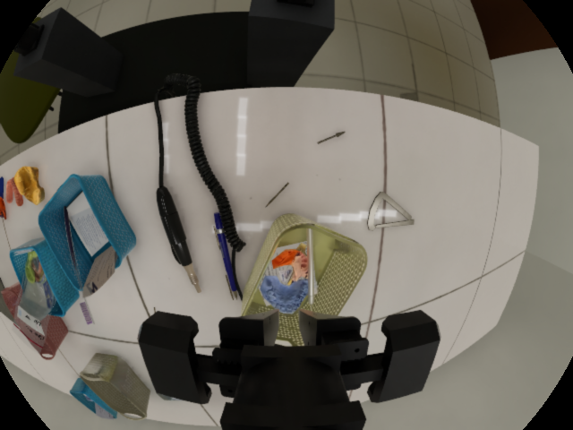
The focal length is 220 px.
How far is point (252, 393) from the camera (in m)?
0.067
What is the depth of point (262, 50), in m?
0.364
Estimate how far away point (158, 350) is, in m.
0.092
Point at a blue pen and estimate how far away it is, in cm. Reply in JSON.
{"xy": [219, 230], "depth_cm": 30.3}
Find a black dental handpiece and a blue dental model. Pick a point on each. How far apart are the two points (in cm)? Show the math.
Black dental handpiece: pixel (163, 200), depth ~ 26.6 cm
Blue dental model: pixel (287, 296), depth ~ 33.4 cm
Difference in the image plane ~ 22.6 cm
Depth difference = 33.4 - 26.6 = 6.8 cm
Total distance = sqrt(difference in the image plane**2 + depth difference**2) = sqrt(22.6**2 + 6.8**2) = 23.6 cm
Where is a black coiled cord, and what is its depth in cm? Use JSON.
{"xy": [216, 189], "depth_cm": 28.5}
